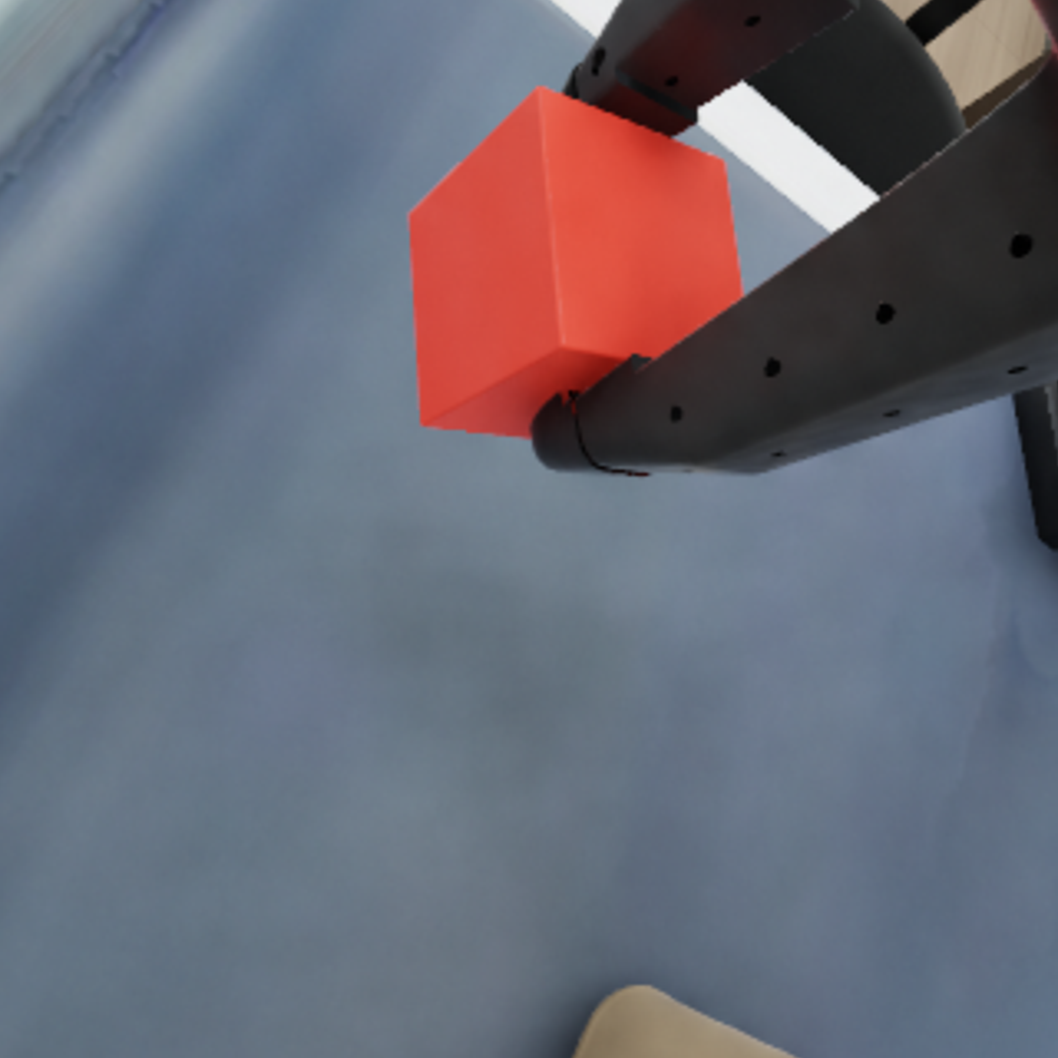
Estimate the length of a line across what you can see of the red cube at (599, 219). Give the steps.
Real size ≈ 4.2 cm
Edge pixels: (417, 347), (700, 149)
Size in the image = sqrt((700 - 417)^2 + (347 - 149)^2) = 345 px
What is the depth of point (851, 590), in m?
0.22
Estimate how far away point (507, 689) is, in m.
0.17
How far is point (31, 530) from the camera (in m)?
0.14
